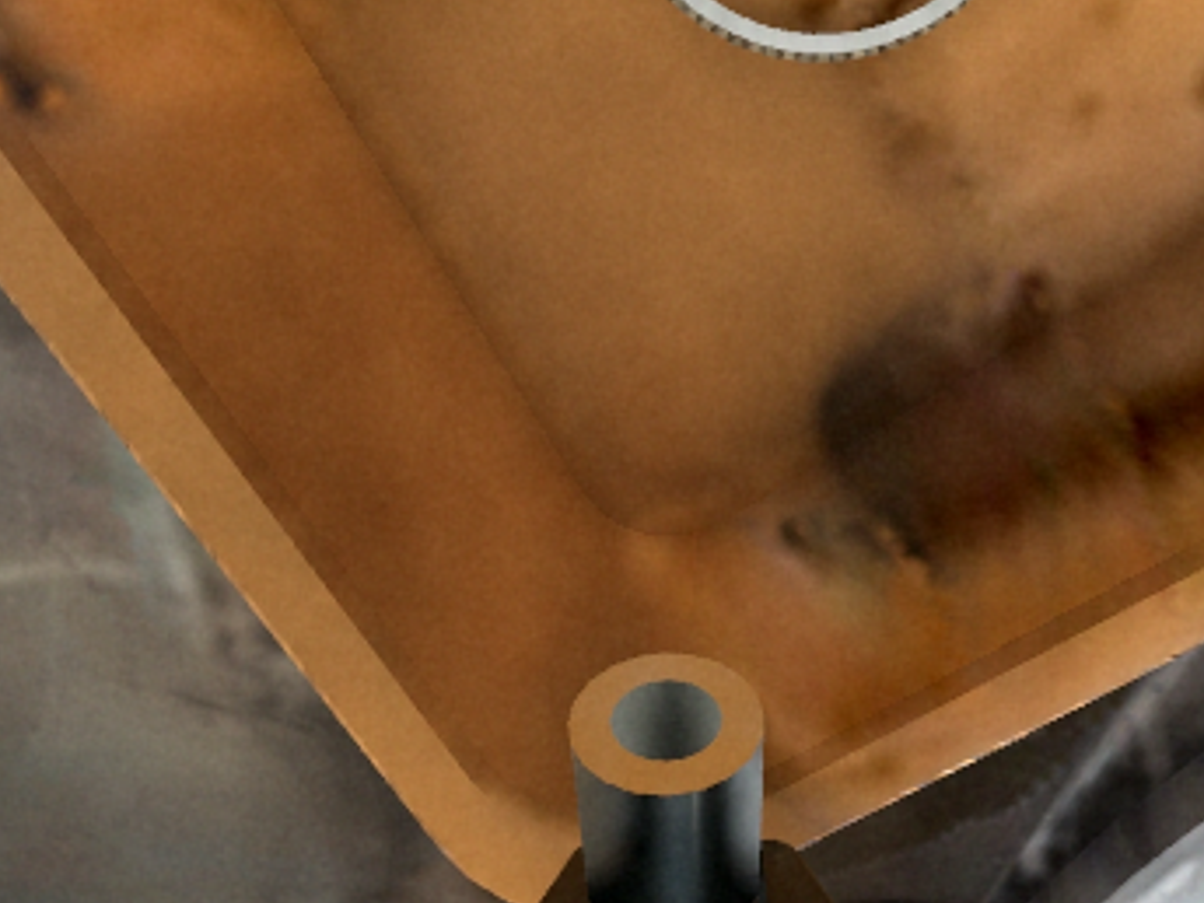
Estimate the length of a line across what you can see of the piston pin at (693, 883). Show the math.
True size: about 1.3 cm
Edges: (588, 883), (759, 883)
Size in the image = 759 - 588 = 171 px
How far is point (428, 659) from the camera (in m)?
0.123
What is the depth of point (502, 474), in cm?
14.0
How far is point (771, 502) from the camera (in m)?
0.151
